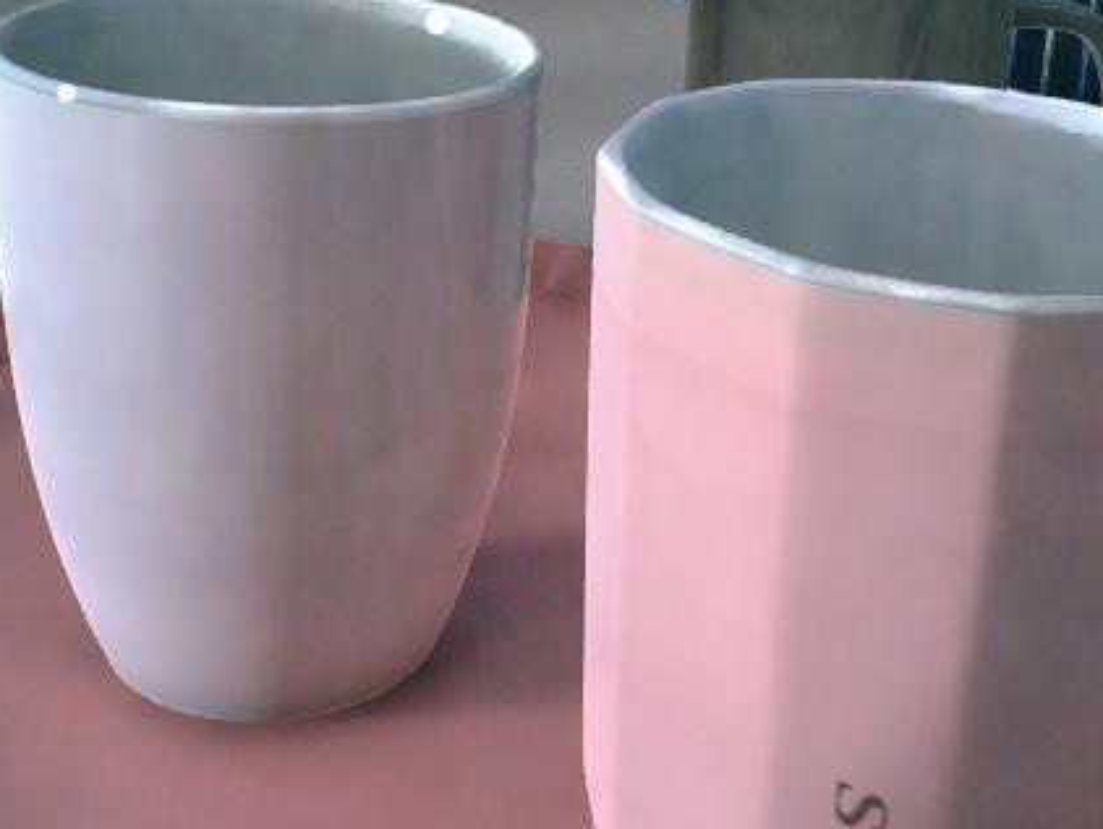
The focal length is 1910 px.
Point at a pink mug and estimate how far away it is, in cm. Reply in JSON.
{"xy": [895, 547], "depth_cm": 18.4}
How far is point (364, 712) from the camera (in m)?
0.302
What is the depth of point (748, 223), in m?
0.247
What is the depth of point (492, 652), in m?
0.322
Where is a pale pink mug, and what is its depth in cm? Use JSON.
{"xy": [223, 166], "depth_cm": 25.1}
